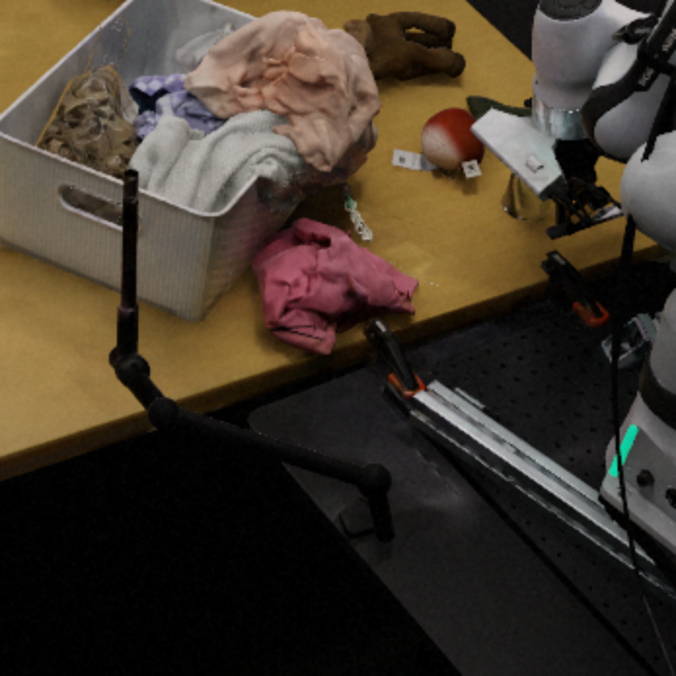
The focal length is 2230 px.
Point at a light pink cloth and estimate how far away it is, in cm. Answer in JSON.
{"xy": [246, 80], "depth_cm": 256.9}
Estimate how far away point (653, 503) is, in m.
2.268
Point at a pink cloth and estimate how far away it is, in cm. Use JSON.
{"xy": [326, 277], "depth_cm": 249.4}
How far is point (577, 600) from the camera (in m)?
2.263
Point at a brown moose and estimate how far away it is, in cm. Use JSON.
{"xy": [390, 39], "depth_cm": 292.0}
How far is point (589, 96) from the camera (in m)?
2.402
